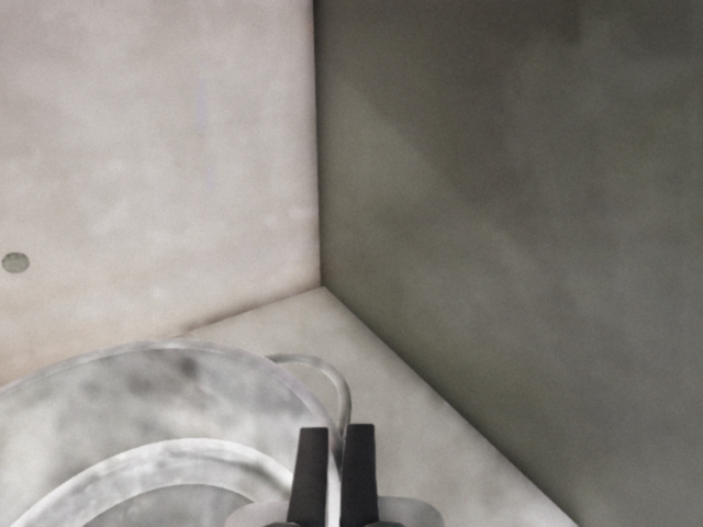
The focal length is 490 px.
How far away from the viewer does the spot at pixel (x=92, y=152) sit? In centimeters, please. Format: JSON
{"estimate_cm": 22.4}
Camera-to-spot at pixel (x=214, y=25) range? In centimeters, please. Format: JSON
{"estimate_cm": 22.9}
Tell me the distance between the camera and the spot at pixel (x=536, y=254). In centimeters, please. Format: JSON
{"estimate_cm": 17.2}
